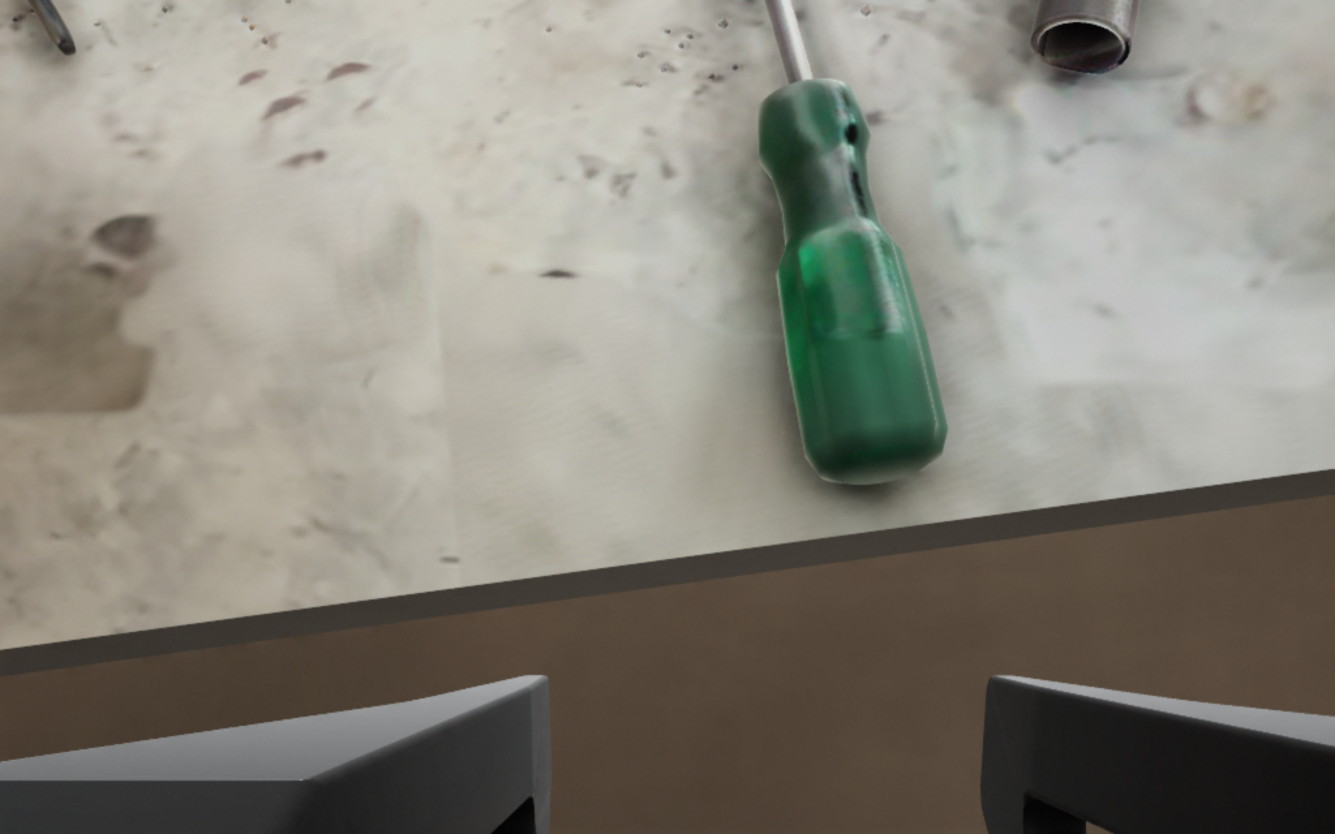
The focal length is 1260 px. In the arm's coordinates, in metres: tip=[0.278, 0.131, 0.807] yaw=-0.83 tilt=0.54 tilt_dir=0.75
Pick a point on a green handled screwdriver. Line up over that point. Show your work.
Green handled screwdriver: at (884, 403)
Spot straight below the gripper: (687, 808)
Gap right in the picture ≈ 0.030 m
Gap up in the picture ≈ 0.066 m
Picture right, in the arm's axes = (cos(yaw), sin(yaw)) = (cos(-0.83), sin(-0.83)) = (0.675, -0.738)
Picture up, in the arm's axes = (-sin(yaw), cos(yaw)) = (0.738, 0.675)
Move = gap right × picture right + gap up × picture up = 0.030 × (0.675, -0.738) + 0.066 × (0.738, 0.675) = (0.069, 0.022) m
New position = tip + move = (0.278, 0.131) + (0.069, 0.022) = (0.347, 0.153) m
Distance to move = √(0.069² + 0.022²) = 0.072 m
Lined up before moving (within 0.02 m)? 0.072 ≥ 0.02, so no
